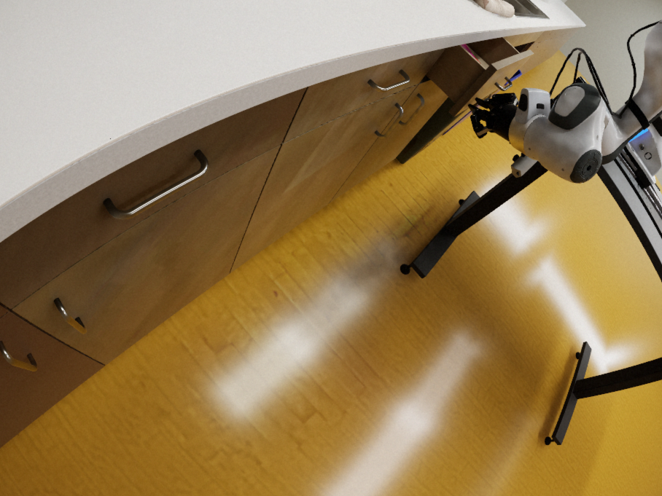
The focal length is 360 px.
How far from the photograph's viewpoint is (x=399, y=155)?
5.180ft

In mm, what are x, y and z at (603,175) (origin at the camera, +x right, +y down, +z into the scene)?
(648, -172, 666)

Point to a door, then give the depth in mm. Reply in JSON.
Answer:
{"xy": [288, 193], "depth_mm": 757}

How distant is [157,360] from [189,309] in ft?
0.595

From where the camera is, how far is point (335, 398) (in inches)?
41.36

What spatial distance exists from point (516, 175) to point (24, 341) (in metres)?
0.917

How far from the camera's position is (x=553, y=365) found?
4.939 feet

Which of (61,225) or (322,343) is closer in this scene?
(61,225)

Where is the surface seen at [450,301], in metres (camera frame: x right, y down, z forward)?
(0.489, 0.219, 1.392)

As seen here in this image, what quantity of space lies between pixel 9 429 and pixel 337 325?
100.7cm

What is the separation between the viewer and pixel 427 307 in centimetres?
133.3

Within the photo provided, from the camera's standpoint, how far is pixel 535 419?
4.346ft

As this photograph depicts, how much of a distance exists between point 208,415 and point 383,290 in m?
0.733

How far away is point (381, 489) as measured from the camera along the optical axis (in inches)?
38.12

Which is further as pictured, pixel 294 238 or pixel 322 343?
pixel 294 238

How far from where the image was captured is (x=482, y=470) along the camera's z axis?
1123 mm

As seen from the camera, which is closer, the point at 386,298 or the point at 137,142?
the point at 137,142

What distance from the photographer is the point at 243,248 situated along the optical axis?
857 mm
